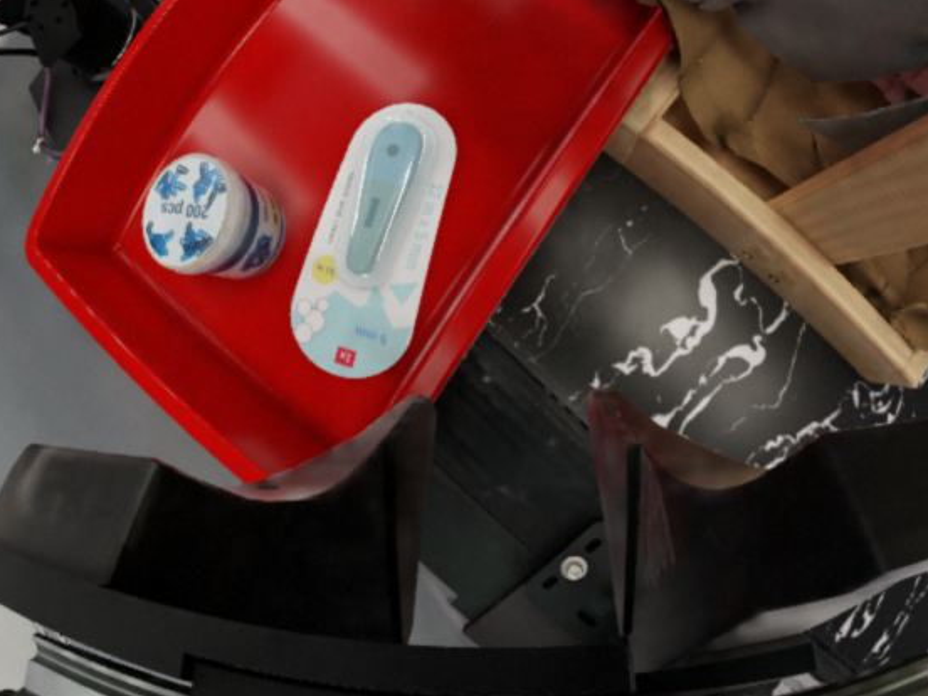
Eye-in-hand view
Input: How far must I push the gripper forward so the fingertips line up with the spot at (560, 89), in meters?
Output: Estimated 0.229 m.
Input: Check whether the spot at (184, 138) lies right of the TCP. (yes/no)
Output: no
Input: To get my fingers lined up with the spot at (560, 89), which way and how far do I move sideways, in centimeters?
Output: Probably 2.9 cm to the right.
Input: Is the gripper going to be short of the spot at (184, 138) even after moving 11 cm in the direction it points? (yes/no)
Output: yes
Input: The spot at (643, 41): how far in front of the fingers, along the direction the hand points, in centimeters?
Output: 17.3 cm in the pointing direction.
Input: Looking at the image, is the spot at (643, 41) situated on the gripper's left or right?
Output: The answer is right.
